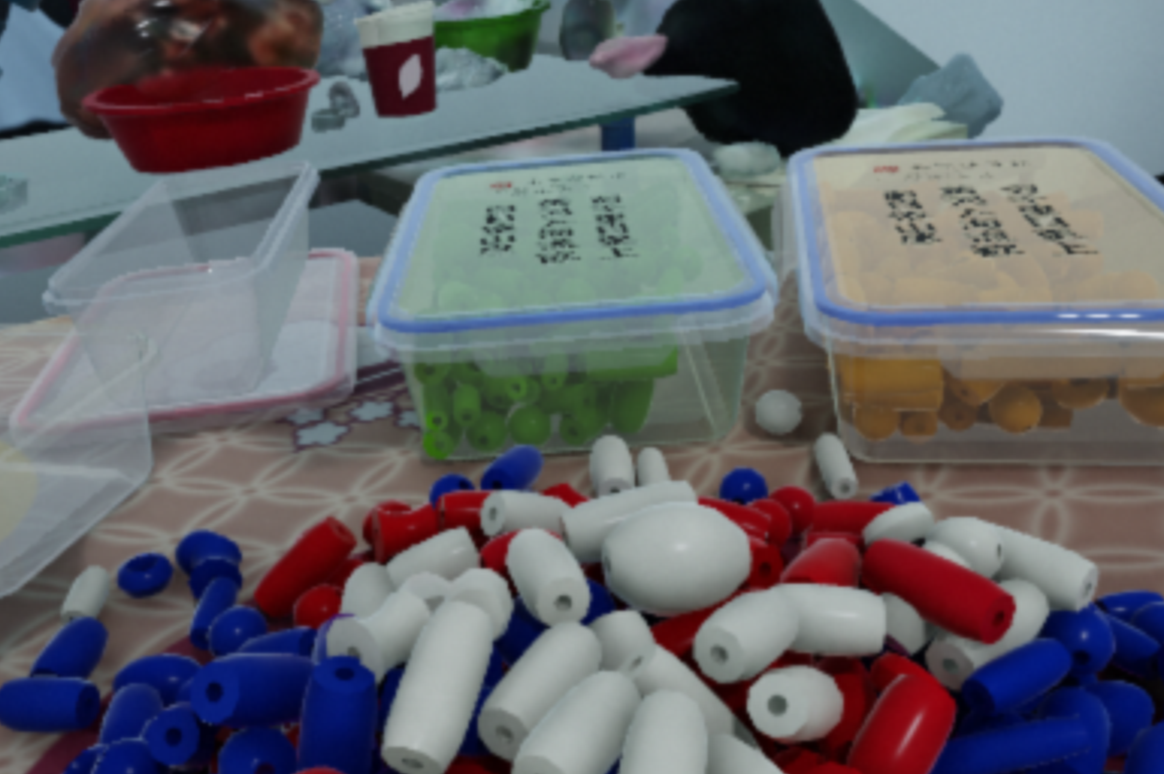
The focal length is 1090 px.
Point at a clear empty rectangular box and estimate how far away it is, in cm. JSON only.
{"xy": [213, 246], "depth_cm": 62.2}
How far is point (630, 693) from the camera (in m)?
0.206
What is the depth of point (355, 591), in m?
0.286
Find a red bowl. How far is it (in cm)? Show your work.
Location: (249, 116)
Endpoints: (112, 134), (308, 106)
Span in the image = sqrt((308 - 112)**2 + (134 - 106)**2) = 198 px
True span ~ 15.1 cm
Distance from the camera = focal length * true span / span in the image = 1090 * 15.1 / 198 = 83.1 cm
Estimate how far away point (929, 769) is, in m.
0.213
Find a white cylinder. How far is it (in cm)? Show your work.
Location: (588, 739)
Endpoints: (547, 715), (609, 770)
Span in the image = sqrt((609 - 547)**2 + (770 - 715)**2) = 83 px
True span ~ 1.4 cm
Distance from the camera = focal length * true span / span in the image = 1090 * 1.4 / 83 = 18.4 cm
